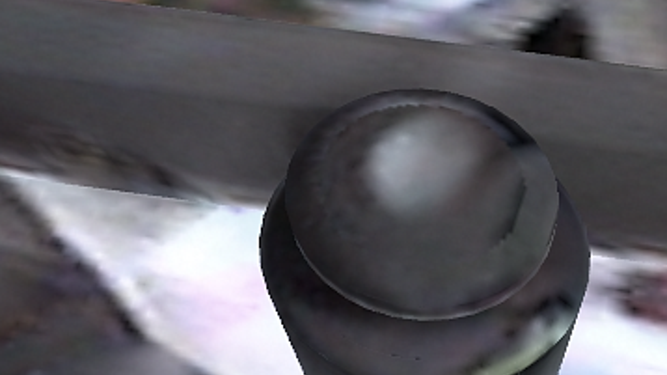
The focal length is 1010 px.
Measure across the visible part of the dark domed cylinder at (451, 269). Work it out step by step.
Real size ≈ 4.9 cm
Endpoints: (289, 341), (579, 213)
Size in pixels = √((579 − 289)² + (341 − 213)²) = 317 px
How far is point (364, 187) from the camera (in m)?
0.139
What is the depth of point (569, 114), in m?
0.189
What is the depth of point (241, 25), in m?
0.197
